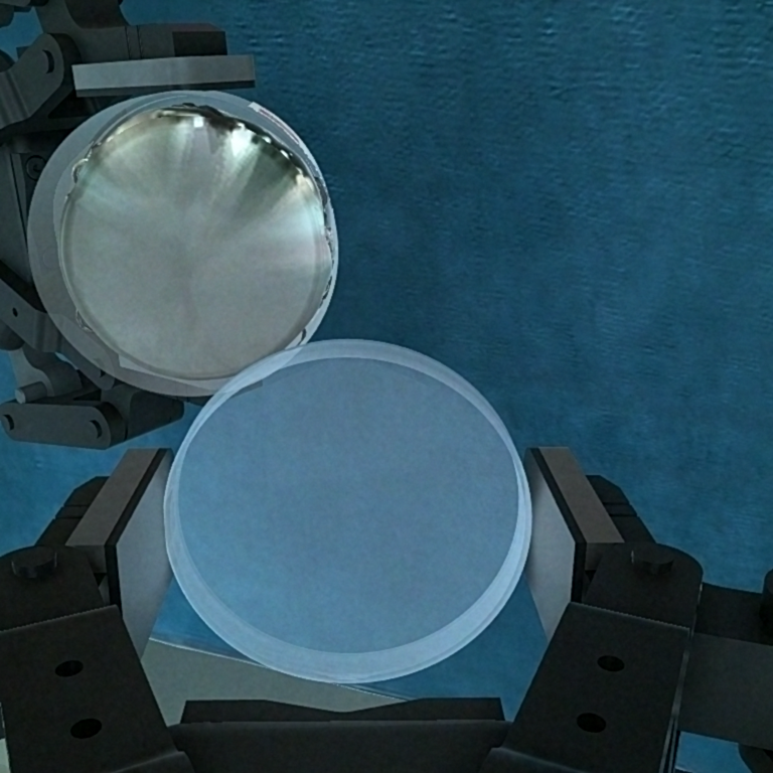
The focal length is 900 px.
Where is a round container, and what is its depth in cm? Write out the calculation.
Position in the image: (235, 242)
Endpoints: (164, 375), (229, 113)
Span in the image = sqrt((229 - 164)**2 + (375 - 113)**2) = 270 px
Physical span ~ 5.2 cm
Depth = focal length * physical span / span in the image = 900 * 5.2 / 270 = 17.3 cm
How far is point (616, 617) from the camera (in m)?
0.090
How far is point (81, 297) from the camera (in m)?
0.172
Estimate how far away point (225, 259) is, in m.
0.172
